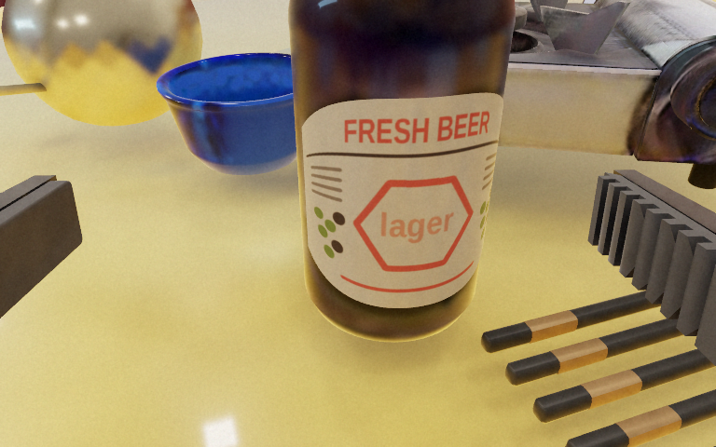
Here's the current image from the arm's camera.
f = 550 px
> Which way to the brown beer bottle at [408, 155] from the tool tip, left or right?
right
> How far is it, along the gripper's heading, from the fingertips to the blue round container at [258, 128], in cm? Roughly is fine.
22
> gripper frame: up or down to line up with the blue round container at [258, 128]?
down
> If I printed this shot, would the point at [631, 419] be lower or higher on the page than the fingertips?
lower
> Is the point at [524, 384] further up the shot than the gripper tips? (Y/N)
N
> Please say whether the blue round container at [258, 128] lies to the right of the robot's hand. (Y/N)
N
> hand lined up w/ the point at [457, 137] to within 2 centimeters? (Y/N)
N
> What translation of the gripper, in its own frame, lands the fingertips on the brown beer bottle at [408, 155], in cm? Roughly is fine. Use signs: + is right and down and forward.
(2, 1, 7)
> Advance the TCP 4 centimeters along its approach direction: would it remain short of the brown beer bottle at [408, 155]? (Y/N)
Y
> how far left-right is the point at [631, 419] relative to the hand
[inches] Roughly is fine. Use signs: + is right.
4
